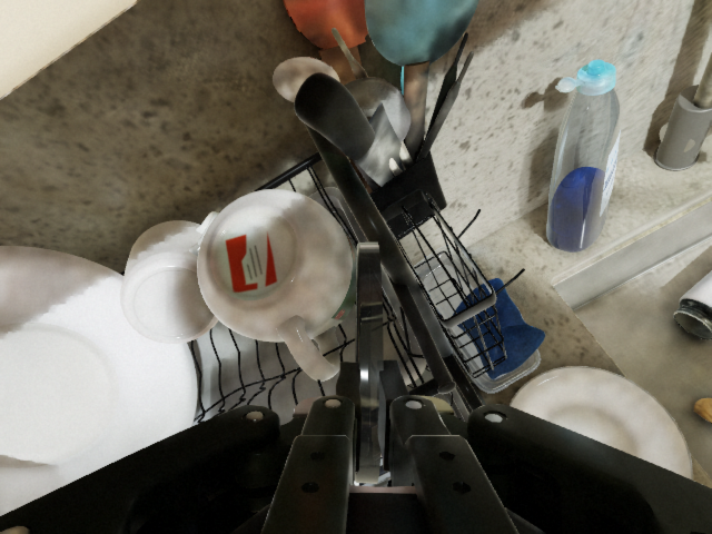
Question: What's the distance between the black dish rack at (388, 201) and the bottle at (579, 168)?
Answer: 8.7 inches

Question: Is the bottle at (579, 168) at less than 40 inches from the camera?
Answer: yes

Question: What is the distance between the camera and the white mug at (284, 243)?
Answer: 10.9 inches

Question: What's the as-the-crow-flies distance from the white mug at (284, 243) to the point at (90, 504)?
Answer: 8.5 inches

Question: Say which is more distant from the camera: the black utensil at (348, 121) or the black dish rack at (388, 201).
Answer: the black dish rack

